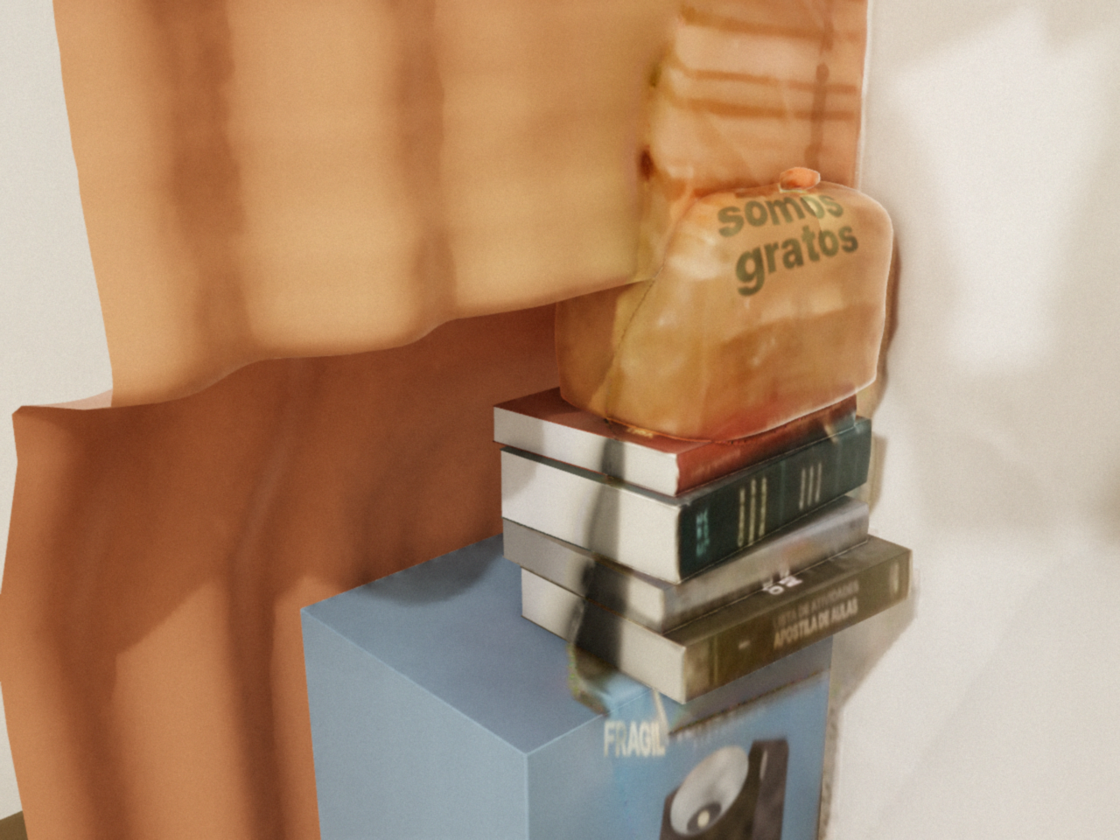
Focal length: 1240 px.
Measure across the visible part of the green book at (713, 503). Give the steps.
Real span ≈ 26.5 cm
Opposite edges: (512, 521), (850, 491)
Span in the image = √((850 − 512)² + (521 − 491)²) = 339 px
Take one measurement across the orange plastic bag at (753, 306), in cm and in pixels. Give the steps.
Real span ≈ 25.7 cm
Opposite edges: (558, 367), (889, 265)
Span in the image = √((889 − 558)² + (367 − 265)²) = 346 px
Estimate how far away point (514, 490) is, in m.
0.919
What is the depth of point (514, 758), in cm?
78.4
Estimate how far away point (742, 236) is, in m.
0.812
